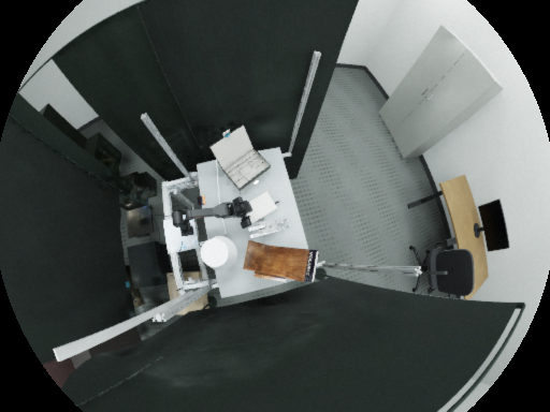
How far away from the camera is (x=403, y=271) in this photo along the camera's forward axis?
0.519m

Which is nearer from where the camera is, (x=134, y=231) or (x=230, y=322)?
(x=230, y=322)

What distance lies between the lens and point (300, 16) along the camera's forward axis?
500 millimetres

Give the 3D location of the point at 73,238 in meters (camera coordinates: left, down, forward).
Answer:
(1.262, 0.205, 0.734)

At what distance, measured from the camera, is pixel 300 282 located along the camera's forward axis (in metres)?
1.955

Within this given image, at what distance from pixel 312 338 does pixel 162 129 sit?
1.456m

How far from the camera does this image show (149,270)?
1578 mm

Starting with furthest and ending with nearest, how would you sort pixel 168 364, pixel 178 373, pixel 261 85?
pixel 261 85 → pixel 168 364 → pixel 178 373

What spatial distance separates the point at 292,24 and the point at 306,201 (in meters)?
1.813

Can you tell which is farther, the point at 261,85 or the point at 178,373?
the point at 261,85

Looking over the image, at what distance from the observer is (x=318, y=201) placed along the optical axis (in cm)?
220.3

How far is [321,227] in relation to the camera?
6.974ft

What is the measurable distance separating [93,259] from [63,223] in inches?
13.38

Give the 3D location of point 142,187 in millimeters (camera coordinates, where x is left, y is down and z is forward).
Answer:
(1476, -209, 1808)

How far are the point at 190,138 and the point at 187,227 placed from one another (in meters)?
0.701

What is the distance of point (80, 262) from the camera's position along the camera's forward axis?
29.17 inches

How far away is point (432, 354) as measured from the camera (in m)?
0.243

